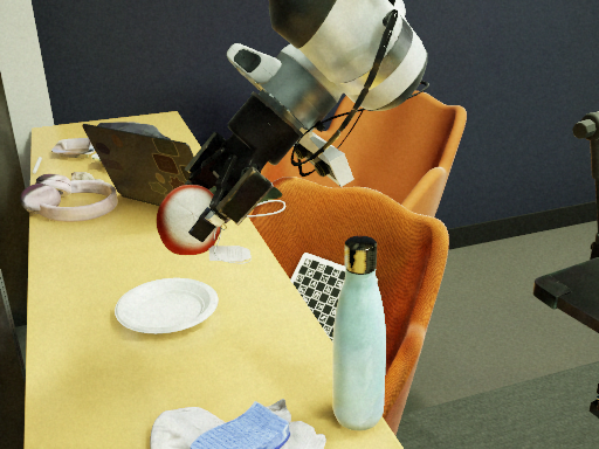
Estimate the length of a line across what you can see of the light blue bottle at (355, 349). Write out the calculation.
Actual size: about 6.7 cm
Edges: (332, 349), (385, 349)
Size in pixels = 385 - 332 = 53 px
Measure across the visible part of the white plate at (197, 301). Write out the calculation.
Actual size: about 17.1 cm
Edges: (116, 305), (217, 305)
Size in pixels = 217 - 116 = 101 px
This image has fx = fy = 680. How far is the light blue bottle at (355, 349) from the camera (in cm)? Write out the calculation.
Depth = focal length * actual size / size in pixels = 680 * 6.7 / 53 = 86.0 cm
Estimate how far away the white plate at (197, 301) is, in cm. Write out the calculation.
Depth = focal length * actual size / size in pixels = 680 * 17.1 / 101 = 115.1 cm
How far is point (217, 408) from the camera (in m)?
0.935
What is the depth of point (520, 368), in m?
2.171
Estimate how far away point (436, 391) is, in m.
2.084
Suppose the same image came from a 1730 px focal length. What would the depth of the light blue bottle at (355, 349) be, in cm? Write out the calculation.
Depth = focal length * actual size / size in pixels = 1730 * 6.7 / 53 = 218.7 cm
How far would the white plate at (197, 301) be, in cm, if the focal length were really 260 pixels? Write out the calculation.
Depth = focal length * actual size / size in pixels = 260 * 17.1 / 101 = 44.0 cm
